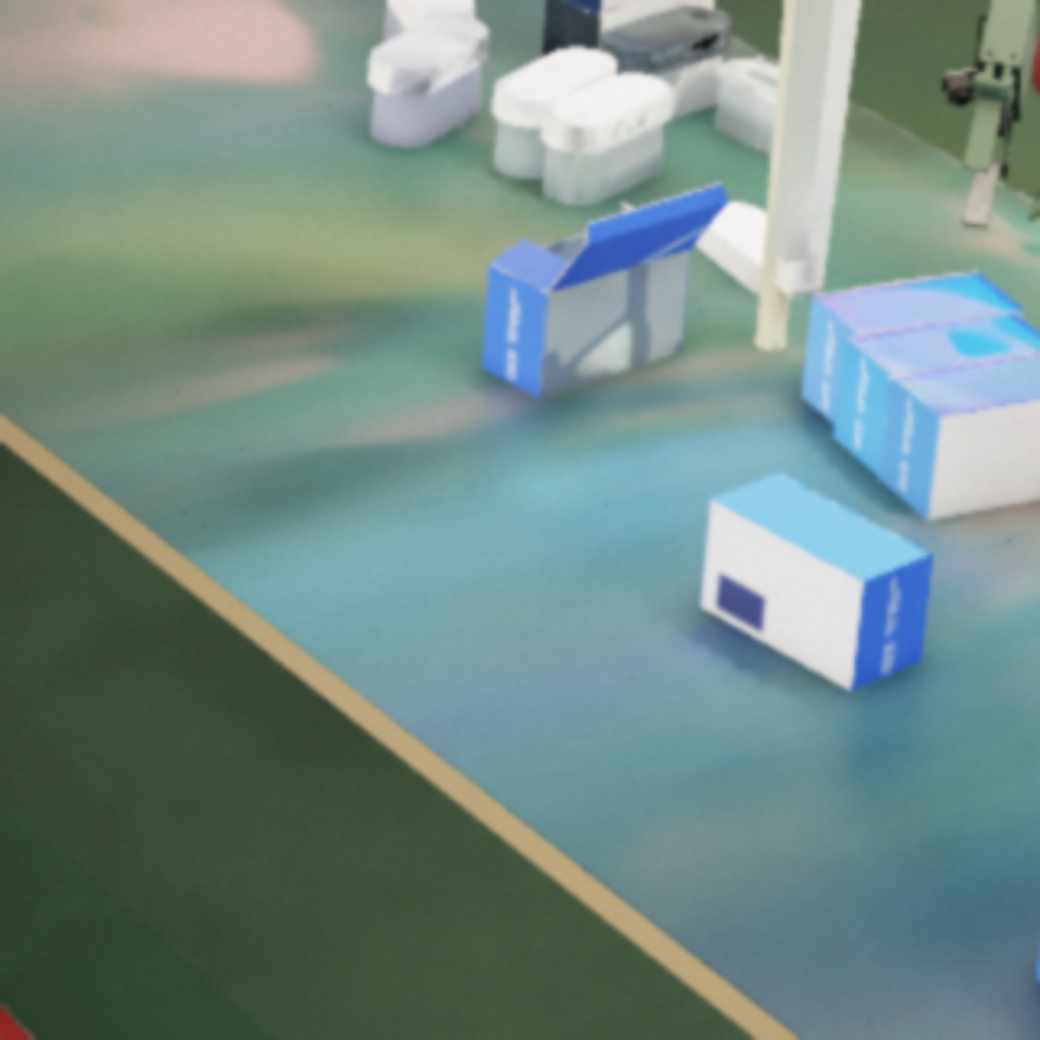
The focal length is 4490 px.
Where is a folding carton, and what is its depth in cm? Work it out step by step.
Position in the image: (807, 602)
Edge pixels: (709, 524), (922, 638)
Span in the image = √((922 - 709)² + (638 - 524)²) = 242 px
Real span ≈ 20.0 cm
Depth = focal length × real span / span in the image = 4490 × 20.0 / 242 = 371.1 cm
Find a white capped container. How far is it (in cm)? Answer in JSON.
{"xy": [602, 167], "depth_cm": 444.0}
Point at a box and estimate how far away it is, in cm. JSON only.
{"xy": [593, 329], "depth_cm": 406.1}
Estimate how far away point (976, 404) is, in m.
3.88
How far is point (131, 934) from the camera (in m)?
4.57
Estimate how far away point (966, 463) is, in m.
3.90
